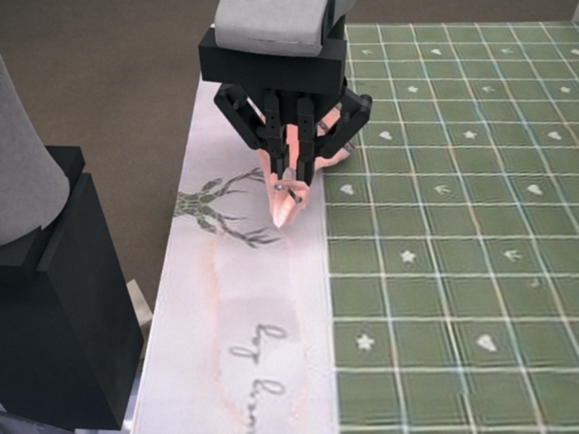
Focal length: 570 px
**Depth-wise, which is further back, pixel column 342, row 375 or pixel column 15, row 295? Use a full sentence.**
Ranking pixel column 342, row 375 and pixel column 15, row 295 by depth, the farther comes out as pixel column 15, row 295.

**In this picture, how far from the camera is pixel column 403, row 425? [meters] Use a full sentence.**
In camera coordinates, pixel column 403, row 425 has a depth of 0.417 m.

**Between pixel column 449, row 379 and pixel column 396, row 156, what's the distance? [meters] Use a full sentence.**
distance from pixel column 449, row 379 to pixel column 396, row 156 is roughly 0.278 m

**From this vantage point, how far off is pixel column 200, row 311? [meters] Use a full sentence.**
The distance between the lens and pixel column 200, row 311 is 0.489 m.

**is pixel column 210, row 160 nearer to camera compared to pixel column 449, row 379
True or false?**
False.

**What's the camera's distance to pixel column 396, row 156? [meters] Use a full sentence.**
From where the picture was taken, pixel column 396, row 156 is about 0.641 m away.

